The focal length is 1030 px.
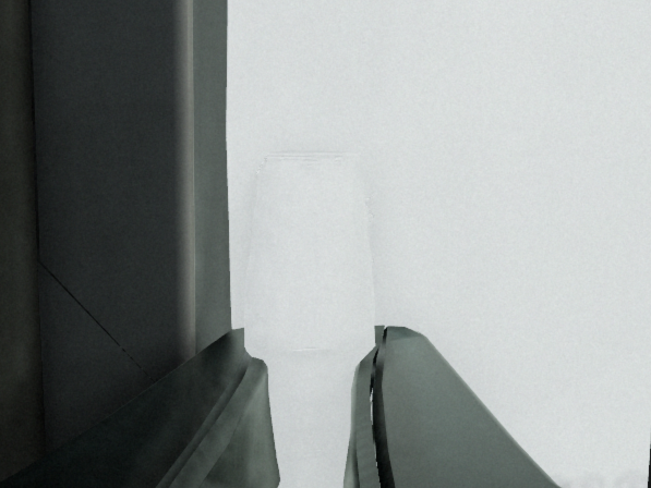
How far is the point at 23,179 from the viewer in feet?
0.252

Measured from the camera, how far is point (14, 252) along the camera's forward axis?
75 millimetres

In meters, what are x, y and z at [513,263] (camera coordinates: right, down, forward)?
(0.015, 0.002, 0.083)

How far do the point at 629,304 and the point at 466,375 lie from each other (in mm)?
15

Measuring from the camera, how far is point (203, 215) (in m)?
0.087

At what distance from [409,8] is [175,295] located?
28 mm

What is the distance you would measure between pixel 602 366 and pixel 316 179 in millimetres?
32

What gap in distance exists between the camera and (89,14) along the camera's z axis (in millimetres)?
78

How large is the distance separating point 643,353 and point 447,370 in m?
0.026

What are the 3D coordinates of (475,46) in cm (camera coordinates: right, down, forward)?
(1.1, -1.5, 7.8)

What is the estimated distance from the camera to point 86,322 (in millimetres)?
81

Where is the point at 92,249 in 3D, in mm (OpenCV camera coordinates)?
(-18, 0, 80)

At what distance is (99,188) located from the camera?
3.13 inches

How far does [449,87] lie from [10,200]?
3.3 centimetres

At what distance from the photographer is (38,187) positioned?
0.080 meters

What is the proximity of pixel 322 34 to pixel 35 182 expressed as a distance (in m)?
0.025

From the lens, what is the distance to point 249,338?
7.4 centimetres

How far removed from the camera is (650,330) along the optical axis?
0.087m
